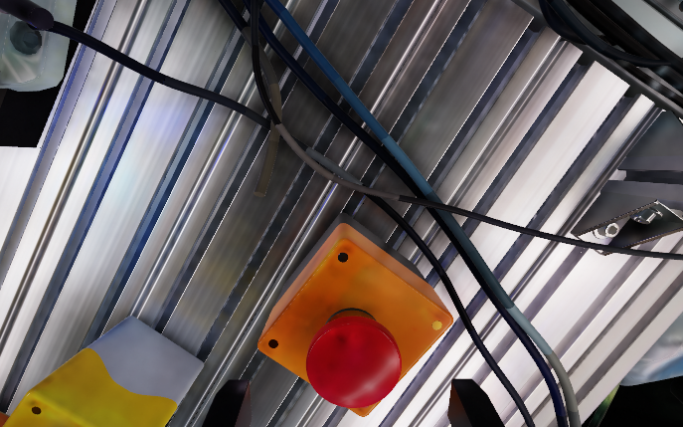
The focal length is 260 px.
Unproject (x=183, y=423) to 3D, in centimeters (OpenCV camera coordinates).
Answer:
(-13.1, 17.4, 21.9)

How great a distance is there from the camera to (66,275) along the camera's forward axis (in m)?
0.20

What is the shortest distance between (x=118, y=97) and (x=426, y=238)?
9.18 inches

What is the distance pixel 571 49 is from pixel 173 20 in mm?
260

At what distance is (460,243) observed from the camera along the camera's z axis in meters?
0.17

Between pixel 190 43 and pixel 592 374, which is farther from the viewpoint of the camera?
pixel 592 374

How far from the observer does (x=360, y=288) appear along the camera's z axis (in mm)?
124

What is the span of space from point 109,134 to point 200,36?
9.1cm

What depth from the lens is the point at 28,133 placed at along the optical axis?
0.17 meters

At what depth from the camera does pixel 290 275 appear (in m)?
0.19

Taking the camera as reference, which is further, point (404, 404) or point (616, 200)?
point (404, 404)

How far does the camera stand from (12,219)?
18.4cm

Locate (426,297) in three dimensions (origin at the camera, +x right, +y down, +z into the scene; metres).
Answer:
(0.041, 0.040, 0.125)

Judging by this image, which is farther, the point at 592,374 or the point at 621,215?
the point at 592,374

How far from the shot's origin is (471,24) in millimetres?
163

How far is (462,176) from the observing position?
0.590ft

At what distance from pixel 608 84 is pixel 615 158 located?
0.166 ft

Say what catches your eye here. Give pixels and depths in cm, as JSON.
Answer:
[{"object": "orange box", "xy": [369, 343], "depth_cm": 10.5}]
